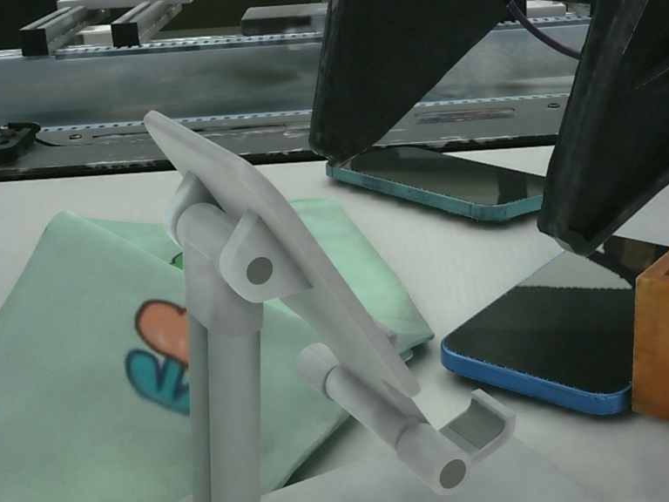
Do you think the point at (300, 86) or the point at (286, 176) is closer to the camera?
=> the point at (286, 176)
Do you think the point at (220, 246) or the black phone at (412, 179) is closer to the camera?
=> the point at (220, 246)
Do you think the point at (403, 397) or the point at (104, 455) is closer to the camera?
=> the point at (403, 397)
Do you think the point at (628, 76) or the point at (133, 109) is closer to the camera?
=> the point at (628, 76)
